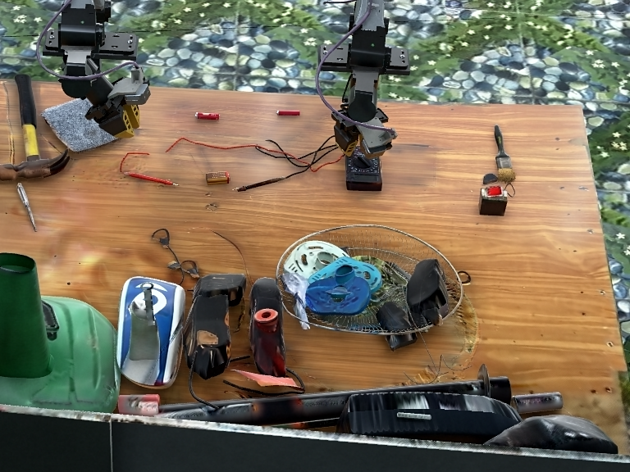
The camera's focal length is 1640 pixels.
d(the blue plastic plate located at (320, 304), the yellow handled hammer located at (33, 159)):
72 centimetres
dist pixel (484, 194) to pixel (28, 229):
93 centimetres
the yellow handled hammer located at (33, 159) z distance from camera:
337 centimetres
range to the blue plastic plate located at (320, 304):
307 centimetres
the light blue slotted cover located at (344, 272) range from camera:
312 centimetres
the round wire mesh located at (294, 280) camera distance:
313 centimetres
